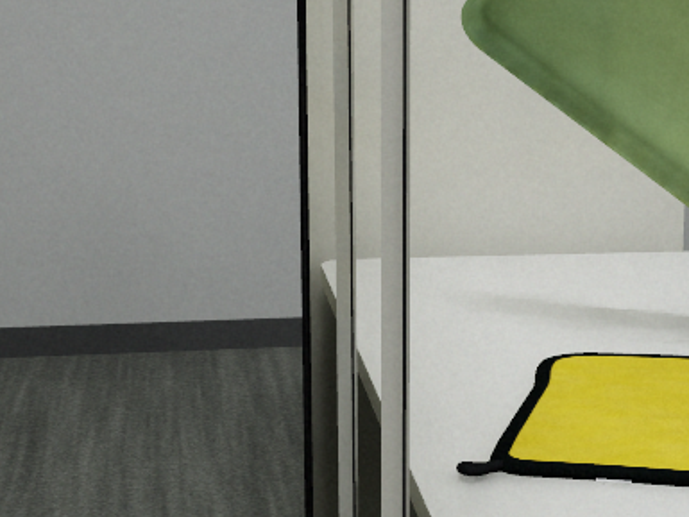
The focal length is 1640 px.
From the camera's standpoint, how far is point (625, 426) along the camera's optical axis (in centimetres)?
108.9

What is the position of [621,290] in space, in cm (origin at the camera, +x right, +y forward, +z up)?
(26.5, 155.8, -3.0)

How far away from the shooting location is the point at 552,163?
1731 mm

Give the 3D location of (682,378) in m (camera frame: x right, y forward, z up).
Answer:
(0.252, 1.211, -0.089)

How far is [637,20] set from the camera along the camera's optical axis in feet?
4.12

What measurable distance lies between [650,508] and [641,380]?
268mm

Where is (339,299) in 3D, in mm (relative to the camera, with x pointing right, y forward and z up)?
(-4, 1315, -33)

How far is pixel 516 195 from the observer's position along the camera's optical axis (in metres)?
1.73

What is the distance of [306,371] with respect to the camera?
68.03 inches

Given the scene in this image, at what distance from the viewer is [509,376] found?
4.099 ft

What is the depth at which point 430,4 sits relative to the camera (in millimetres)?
1693

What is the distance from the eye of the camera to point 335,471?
1764 mm

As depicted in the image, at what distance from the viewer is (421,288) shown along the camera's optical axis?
5.160 ft
